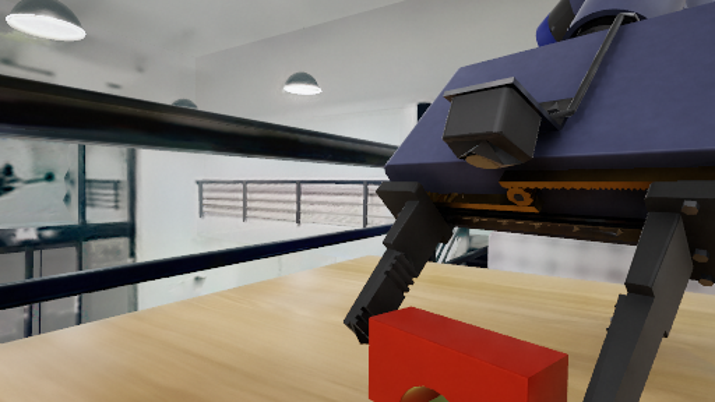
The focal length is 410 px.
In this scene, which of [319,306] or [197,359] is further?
[319,306]

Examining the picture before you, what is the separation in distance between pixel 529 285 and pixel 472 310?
17.2 cm

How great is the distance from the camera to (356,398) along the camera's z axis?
26.7 centimetres

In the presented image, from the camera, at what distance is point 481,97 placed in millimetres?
136

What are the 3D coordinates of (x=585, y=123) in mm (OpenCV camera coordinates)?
(80, -27, 144)

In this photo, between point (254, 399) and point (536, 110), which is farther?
point (254, 399)

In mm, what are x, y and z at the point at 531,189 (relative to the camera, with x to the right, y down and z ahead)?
(66, -4, 154)

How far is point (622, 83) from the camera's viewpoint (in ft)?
0.49

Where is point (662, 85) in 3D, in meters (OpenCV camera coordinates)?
(0.102, -0.038, 0.136)

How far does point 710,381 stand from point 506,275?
0.36 m

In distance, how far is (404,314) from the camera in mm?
151

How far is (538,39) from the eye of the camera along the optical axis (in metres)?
0.33

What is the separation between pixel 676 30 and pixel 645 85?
0.111 ft

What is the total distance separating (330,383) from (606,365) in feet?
0.73

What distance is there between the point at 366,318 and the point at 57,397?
0.24 meters

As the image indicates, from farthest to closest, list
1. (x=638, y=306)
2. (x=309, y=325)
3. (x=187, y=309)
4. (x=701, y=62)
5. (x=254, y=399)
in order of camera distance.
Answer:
1. (x=187, y=309)
2. (x=309, y=325)
3. (x=254, y=399)
4. (x=701, y=62)
5. (x=638, y=306)

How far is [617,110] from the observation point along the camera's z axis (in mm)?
139

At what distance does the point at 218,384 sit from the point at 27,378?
0.14 m

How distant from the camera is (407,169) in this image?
19.9 cm

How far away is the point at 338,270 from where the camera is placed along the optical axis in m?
0.69

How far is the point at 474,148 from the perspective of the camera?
5.34 inches

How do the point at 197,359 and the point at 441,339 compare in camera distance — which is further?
the point at 197,359

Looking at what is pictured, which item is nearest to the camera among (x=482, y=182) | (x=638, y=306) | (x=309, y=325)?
(x=638, y=306)
